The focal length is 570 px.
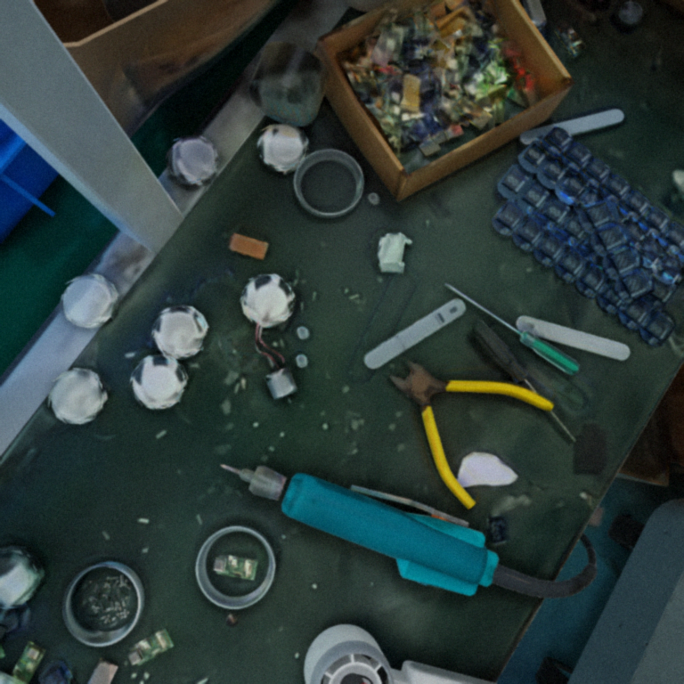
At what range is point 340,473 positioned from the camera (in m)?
0.45

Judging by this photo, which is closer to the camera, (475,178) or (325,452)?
(325,452)

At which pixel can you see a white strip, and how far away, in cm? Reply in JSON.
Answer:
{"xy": [556, 329], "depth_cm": 46.8}

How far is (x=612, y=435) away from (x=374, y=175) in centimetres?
29.2

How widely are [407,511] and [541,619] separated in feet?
2.89

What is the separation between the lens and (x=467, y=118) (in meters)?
0.47

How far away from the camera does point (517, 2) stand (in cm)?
46.0

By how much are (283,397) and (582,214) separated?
0.29 m

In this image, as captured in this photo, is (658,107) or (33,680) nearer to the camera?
(33,680)

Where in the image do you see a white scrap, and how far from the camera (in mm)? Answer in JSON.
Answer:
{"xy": [479, 473], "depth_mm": 451}

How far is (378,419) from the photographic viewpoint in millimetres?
458

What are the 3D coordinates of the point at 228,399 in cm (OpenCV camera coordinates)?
(-9.2, 4.6, 45.8)

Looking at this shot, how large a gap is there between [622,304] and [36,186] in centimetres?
50.4

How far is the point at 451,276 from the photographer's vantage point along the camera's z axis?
477 mm

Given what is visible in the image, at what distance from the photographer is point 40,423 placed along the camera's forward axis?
45.3cm

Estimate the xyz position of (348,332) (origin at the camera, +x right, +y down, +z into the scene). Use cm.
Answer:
(0.5, -0.8, 46.8)

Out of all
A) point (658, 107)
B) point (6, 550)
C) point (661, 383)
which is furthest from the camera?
point (658, 107)

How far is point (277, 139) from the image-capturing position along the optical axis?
47.9cm

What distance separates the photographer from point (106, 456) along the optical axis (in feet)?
1.48
